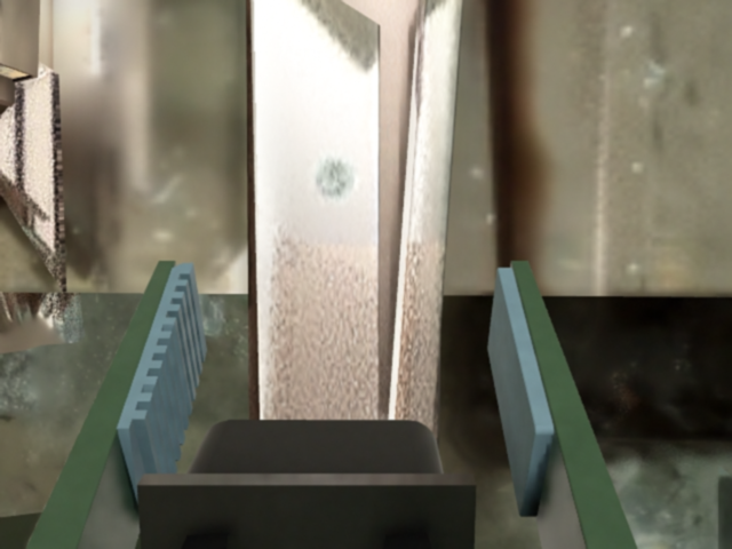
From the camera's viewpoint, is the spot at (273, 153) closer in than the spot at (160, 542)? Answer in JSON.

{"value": false}

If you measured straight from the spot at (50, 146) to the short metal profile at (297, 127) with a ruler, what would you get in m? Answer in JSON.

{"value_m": 0.080}

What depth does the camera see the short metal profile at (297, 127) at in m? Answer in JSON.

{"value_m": 0.181}

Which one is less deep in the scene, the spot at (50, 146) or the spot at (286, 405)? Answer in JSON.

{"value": "spot at (286, 405)"}

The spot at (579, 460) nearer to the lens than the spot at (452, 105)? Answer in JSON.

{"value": true}

